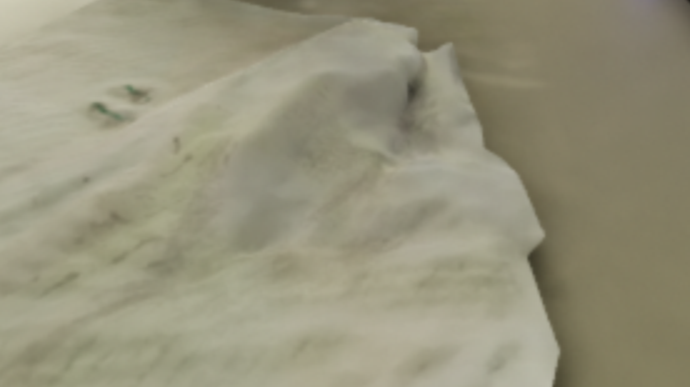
how far the surface at x=276, y=218 from the surface at x=271, y=348
Answer in centimetres. Roughly is fine. Approx. 4 cm.
Depth reading at the surface at x=486, y=218? Answer in centimetres. Roughly is fine. Approx. 15 cm.
Depth estimate for the surface at x=288, y=313, please. Answer in centimetres. Roughly is fine. Approx. 14 cm.
How far is the surface at x=276, y=218 from where the picture was taken? Answer in centimetres. Roughly is fine. Approx. 16 cm.
Which is the more distant of the surface at x=428, y=116 and the surface at x=271, y=348? The surface at x=428, y=116.
closest to cam between the surface at x=261, y=348 and the surface at x=391, y=158? The surface at x=261, y=348.
